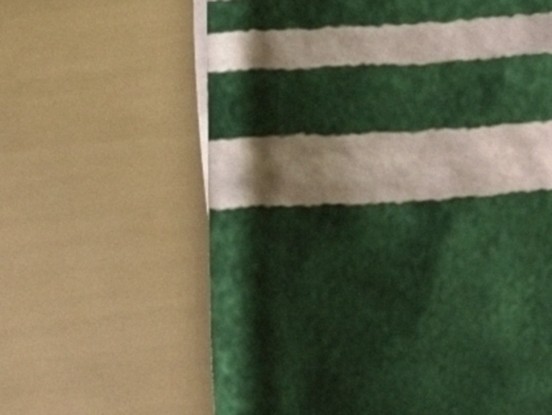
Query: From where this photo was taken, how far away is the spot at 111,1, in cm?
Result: 15.4 centimetres
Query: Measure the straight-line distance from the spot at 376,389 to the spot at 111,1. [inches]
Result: 3.3 inches
